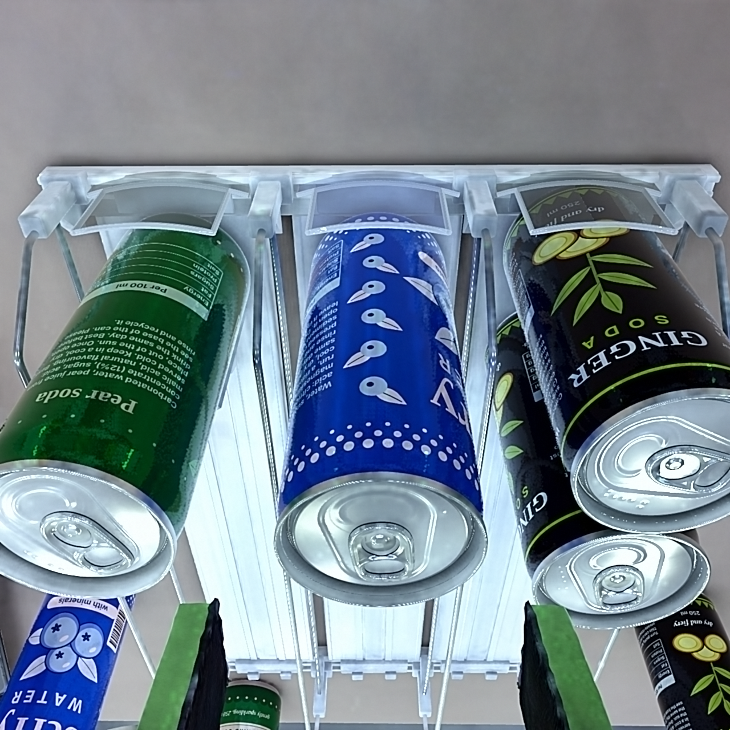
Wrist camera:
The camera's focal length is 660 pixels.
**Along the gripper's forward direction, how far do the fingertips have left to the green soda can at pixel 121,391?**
Close to 4.3 cm.

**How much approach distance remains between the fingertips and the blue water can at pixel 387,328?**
6.7 cm forward.

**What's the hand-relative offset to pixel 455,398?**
2.3 cm right, 2.7 cm up and 5.1 cm forward.

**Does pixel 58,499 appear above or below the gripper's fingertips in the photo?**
In the photo, pixel 58,499 is above the gripper's fingertips.

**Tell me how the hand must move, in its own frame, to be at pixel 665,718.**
Head 17.4 cm right, 23.7 cm down and 16.0 cm forward.

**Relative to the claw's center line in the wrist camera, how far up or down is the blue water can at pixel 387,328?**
Estimate: 4.1 cm up.

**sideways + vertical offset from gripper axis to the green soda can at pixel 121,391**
The in-plane displacement from the gripper axis to the green soda can at pixel 121,391 amounts to 6.3 cm left and 3.3 cm up.

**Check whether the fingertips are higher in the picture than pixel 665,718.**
Yes.

